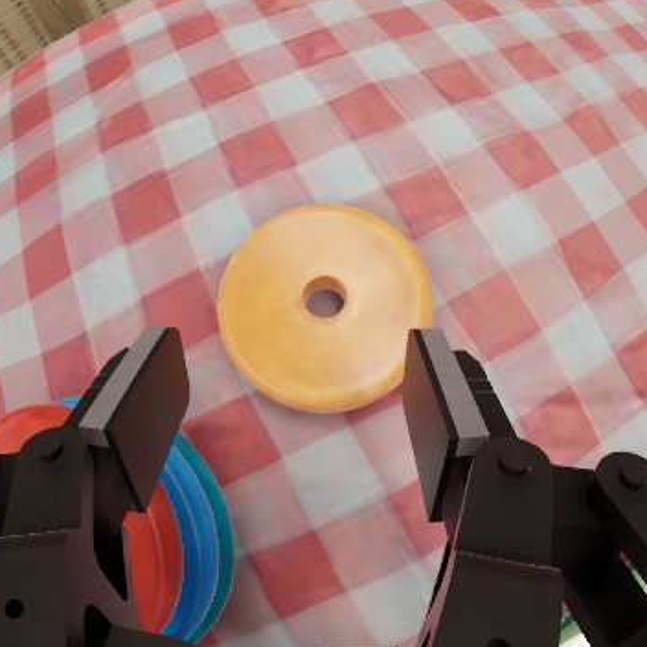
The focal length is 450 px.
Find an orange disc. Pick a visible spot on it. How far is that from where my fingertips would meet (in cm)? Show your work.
Where the fingertips would meet: pixel (291, 371), depth: about 9.8 cm
Orange disc: pixel (339, 370), depth: about 16.2 cm
Ahead = object depth - fingertip depth = 16.2 - 9.8 = 6.4 cm
Right of the fingertips: about 1.2 cm
Down from the fingertips: about 1.0 cm
Straight-line distance = sqrt(ahead^2 + right^2 + down^2) = sqrt(6.4^2 + 1.2^2 + 1.0^2) = 6.6 cm
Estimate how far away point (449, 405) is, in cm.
7.0
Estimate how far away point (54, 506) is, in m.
0.047
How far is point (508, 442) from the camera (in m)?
0.060
